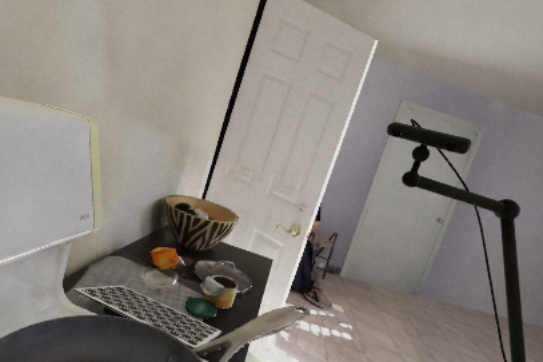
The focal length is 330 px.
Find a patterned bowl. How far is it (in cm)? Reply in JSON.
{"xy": [207, 237], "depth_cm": 123.6}
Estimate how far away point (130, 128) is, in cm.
96.0
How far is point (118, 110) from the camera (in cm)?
87.6
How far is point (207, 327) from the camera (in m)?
0.806
